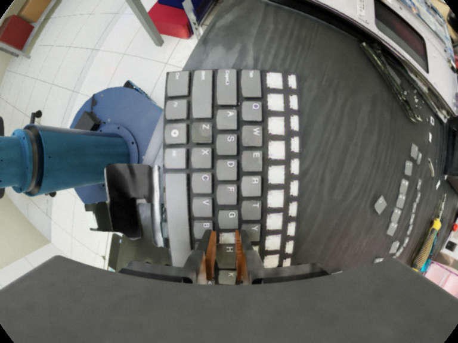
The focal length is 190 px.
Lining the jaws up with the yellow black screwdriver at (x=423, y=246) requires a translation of 26.4 cm right and 5.5 cm down.
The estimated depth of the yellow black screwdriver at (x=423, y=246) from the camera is 14.3 cm.
